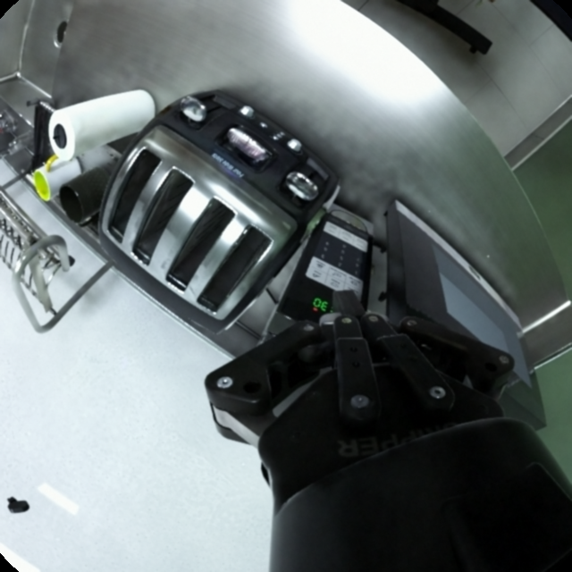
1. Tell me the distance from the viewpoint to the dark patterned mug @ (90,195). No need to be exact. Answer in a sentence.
It's roughly 44 cm from the lens.
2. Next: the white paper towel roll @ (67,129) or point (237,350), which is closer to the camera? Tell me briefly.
Looks like the white paper towel roll @ (67,129).
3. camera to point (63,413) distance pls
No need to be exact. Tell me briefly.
38 cm, roughly.
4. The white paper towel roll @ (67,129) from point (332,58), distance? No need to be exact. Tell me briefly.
Just about 40 cm.
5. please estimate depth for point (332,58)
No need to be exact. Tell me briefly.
Maybe 29 cm.
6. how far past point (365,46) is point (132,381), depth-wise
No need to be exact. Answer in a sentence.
That's about 26 cm.
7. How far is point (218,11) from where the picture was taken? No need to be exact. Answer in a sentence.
It's 26 cm away.
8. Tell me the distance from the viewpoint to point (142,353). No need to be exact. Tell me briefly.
About 57 cm.
